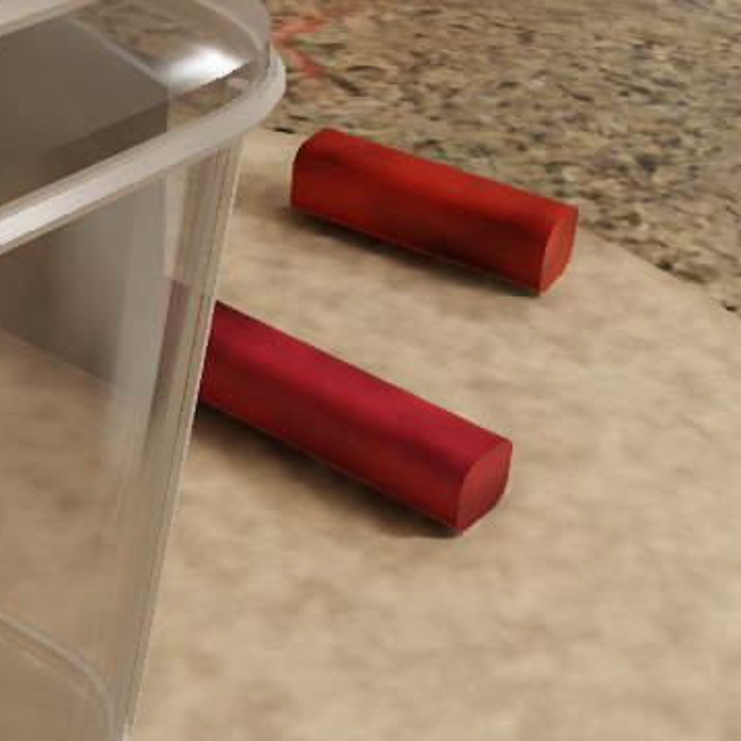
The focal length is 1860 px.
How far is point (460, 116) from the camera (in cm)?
52.2
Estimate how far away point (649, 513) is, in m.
0.36
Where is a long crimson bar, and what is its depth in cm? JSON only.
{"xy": [318, 385], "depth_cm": 35.8}
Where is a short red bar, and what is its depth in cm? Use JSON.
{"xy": [375, 192], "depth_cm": 43.5}
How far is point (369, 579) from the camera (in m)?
0.34
